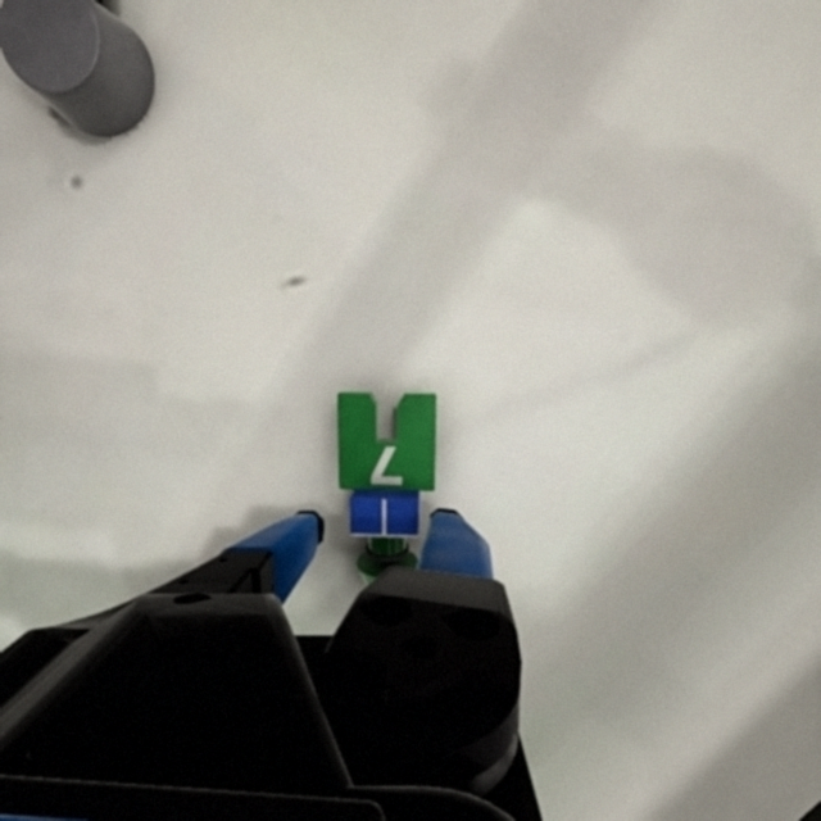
When the point at [361, 227] and the green blue toy are compared by distance to the fingertips, the closer is the green blue toy.
To face the point at [697, 293] head-on, the hand should translate 0.106m to the right and 0.068m up.
Along the gripper's pointing direction, the point at [172, 458] lies ahead of the fingertips by 0.034m.
